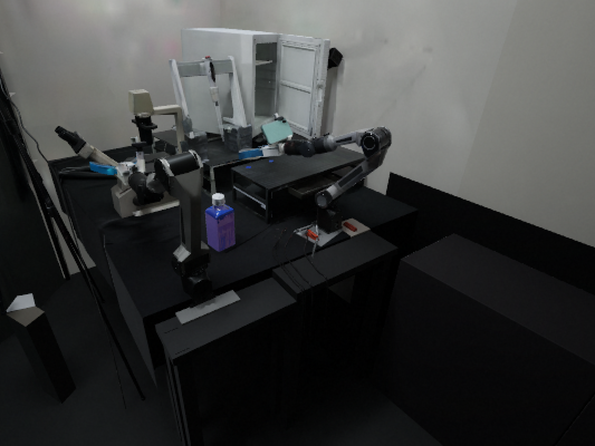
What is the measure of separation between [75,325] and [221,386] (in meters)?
0.877

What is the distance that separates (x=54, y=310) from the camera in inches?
74.46

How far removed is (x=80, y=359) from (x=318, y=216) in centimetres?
131.8

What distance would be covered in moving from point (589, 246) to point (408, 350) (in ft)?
2.241

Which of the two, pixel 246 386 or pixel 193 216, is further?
pixel 246 386

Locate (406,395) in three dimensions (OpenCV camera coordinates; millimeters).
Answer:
(444, 704, 1486)

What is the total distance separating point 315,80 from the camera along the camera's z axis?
1582 mm

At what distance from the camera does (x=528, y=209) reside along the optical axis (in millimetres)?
1243

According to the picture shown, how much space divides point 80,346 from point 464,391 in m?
1.695

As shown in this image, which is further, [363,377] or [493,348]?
[363,377]

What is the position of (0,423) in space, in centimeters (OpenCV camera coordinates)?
(-117.8, 79.4, 136.7)

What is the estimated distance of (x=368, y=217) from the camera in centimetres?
146.2

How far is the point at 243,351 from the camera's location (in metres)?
1.744

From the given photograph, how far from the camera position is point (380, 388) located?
1.600 meters

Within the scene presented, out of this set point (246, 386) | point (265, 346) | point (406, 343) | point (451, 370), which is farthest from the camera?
point (265, 346)

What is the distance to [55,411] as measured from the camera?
4.663ft

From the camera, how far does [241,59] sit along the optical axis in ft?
4.926
